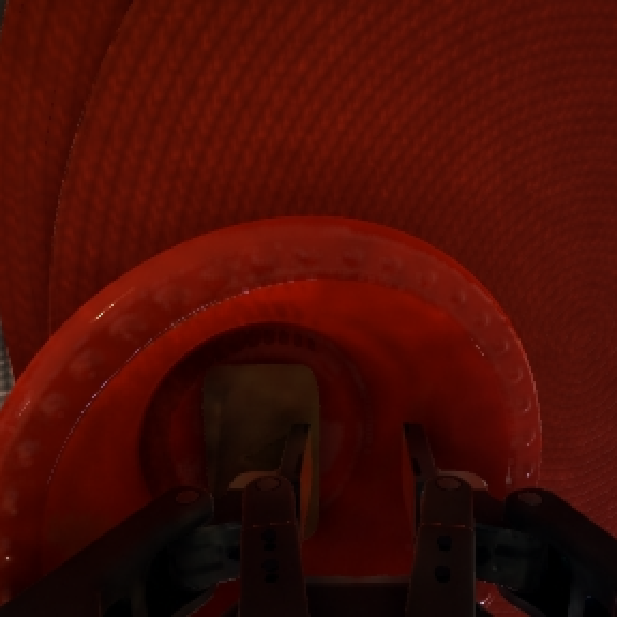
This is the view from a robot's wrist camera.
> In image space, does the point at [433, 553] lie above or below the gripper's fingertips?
Below.
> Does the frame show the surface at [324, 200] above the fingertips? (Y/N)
Y.
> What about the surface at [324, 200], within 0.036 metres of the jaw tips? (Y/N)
N.
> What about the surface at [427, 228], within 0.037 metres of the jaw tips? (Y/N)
N.
